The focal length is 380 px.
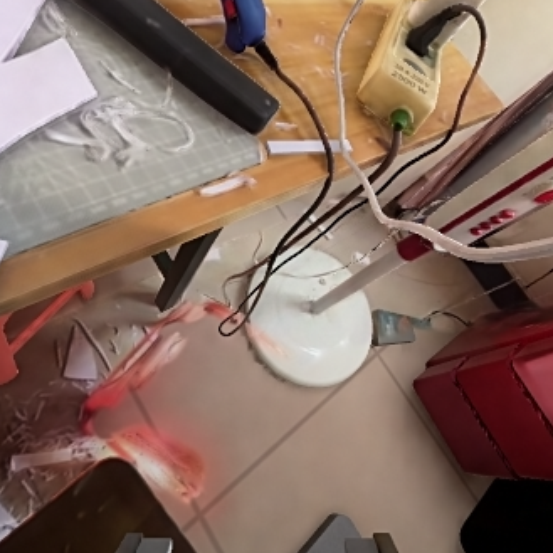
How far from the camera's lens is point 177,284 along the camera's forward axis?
0.744 metres

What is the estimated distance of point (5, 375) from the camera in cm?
70.8

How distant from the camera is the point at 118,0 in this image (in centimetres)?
18.9

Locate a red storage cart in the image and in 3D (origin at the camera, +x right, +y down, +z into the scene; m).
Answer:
[488,389], at (0.495, 0.239, 0.922)

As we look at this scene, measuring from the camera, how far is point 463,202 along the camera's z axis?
1.891 ft

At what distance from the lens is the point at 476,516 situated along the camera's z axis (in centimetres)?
102.0

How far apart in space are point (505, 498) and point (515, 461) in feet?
0.475

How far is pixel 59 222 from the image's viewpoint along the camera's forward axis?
15.7 cm

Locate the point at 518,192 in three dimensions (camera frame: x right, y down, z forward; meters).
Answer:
(0.326, -0.125, 0.503)

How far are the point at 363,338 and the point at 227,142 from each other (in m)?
0.933

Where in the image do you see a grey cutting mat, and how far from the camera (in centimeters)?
(54, 197), 16.0 centimeters

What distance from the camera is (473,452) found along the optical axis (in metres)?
1.033

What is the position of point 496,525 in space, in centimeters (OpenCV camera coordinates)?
(51.5, 55.5, 95.7)

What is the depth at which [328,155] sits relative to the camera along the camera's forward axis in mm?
239
